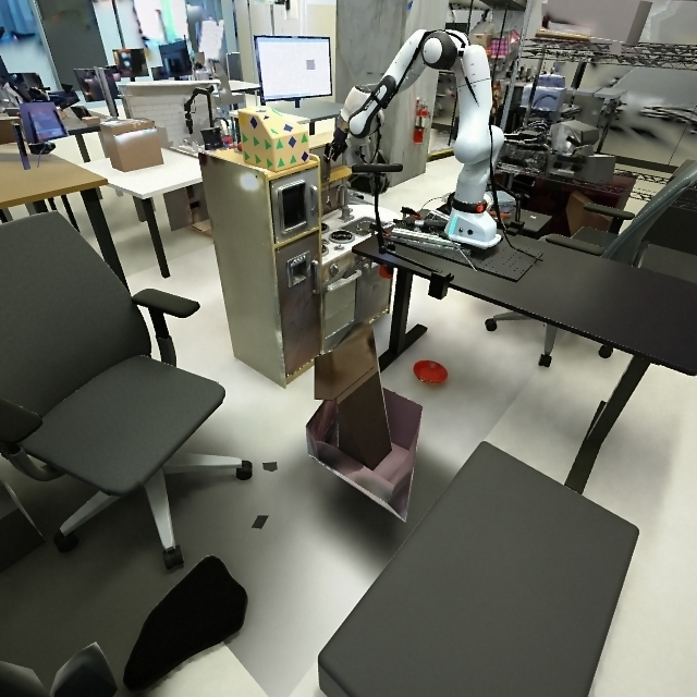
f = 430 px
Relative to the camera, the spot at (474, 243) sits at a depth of 5.4 ft.
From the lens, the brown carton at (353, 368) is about 4.6 ft away.
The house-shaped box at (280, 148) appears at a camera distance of 4.9 ft.
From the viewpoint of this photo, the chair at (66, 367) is 4.6 ft away.
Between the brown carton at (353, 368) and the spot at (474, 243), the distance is 2.3 ft.
